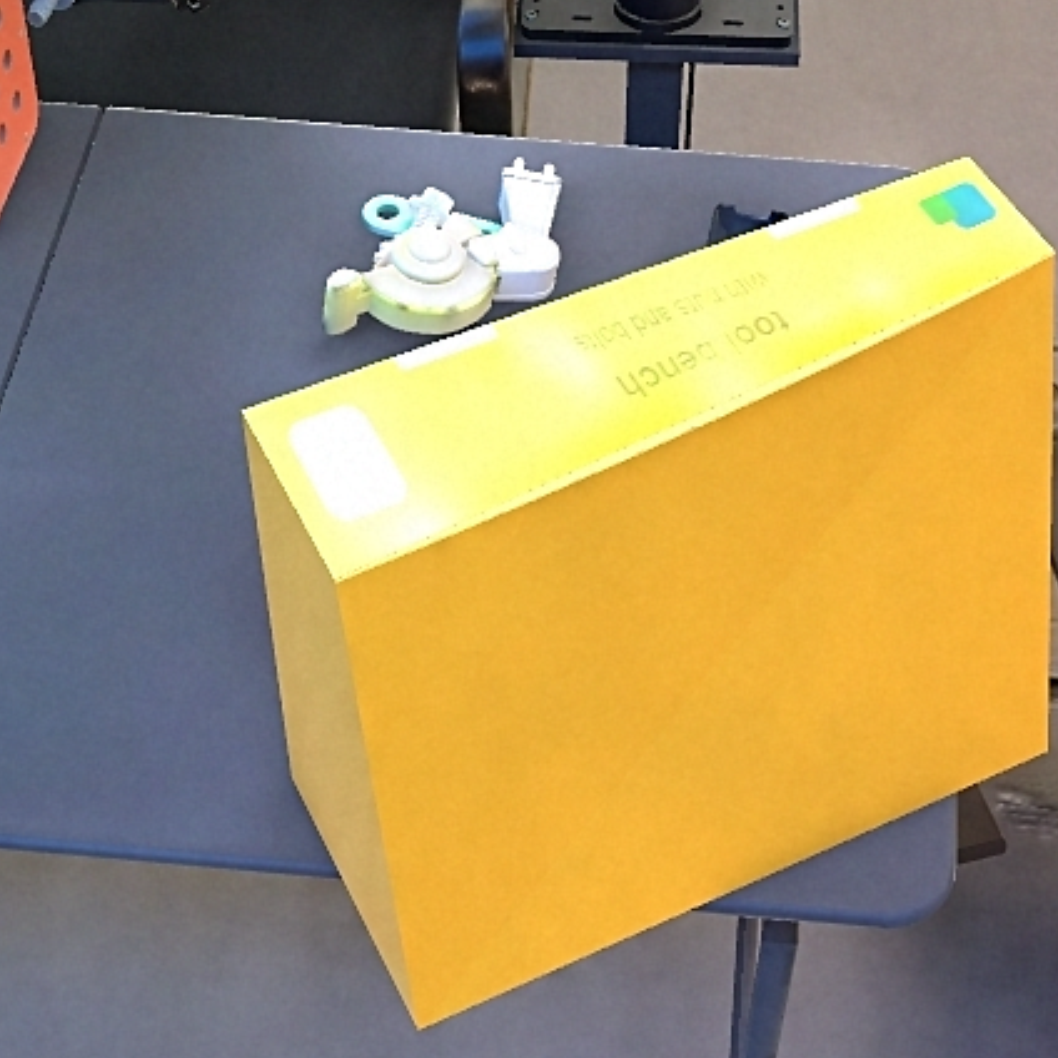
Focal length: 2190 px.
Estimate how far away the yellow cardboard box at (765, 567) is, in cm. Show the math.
Physical span ~ 40.8 cm
Endpoints: (287, 734), (1050, 468)
Apparent span = sqrt((1050 - 287)**2 + (734 - 468)**2) = 808 px
Distance from the camera = focal length * physical span / apparent span = 2190 * 40.8 / 808 = 110.6 cm
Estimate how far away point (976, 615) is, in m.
1.146
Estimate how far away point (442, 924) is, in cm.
108.3
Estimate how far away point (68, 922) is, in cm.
194.3
